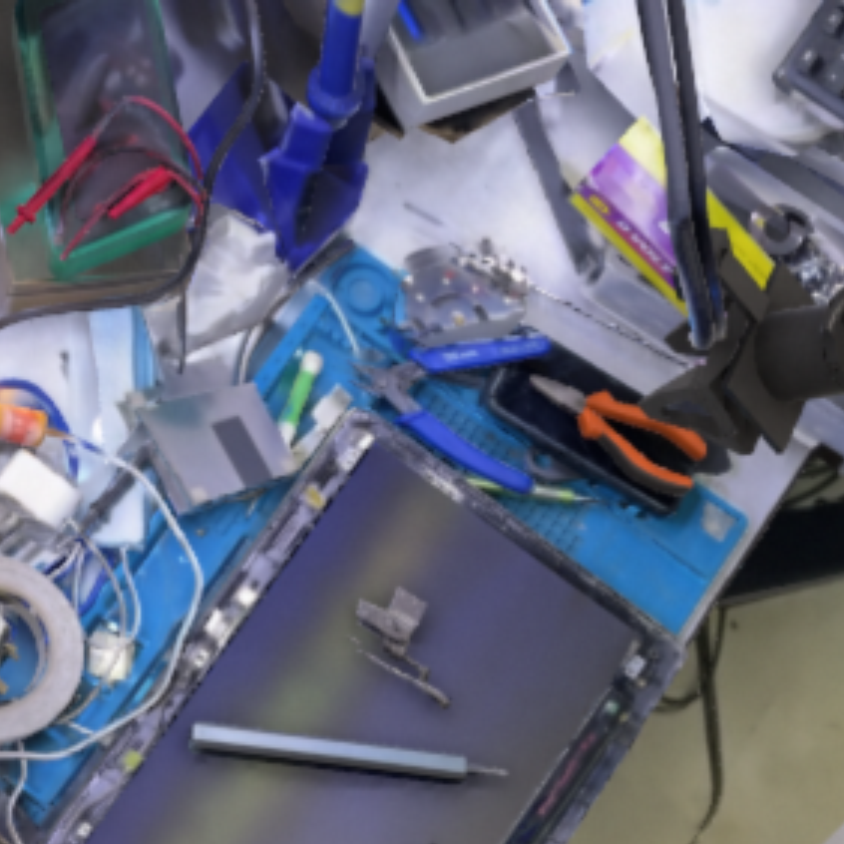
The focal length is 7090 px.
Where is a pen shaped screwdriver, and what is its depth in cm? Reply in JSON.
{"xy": [393, 758], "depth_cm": 436.9}
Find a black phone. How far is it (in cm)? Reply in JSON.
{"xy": [507, 408], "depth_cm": 448.6}
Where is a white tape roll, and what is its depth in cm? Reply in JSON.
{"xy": [67, 656], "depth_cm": 432.3}
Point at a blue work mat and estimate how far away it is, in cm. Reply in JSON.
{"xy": [644, 561], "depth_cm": 450.9}
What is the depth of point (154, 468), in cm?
439.4
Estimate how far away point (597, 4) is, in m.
4.597
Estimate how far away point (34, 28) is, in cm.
440.9
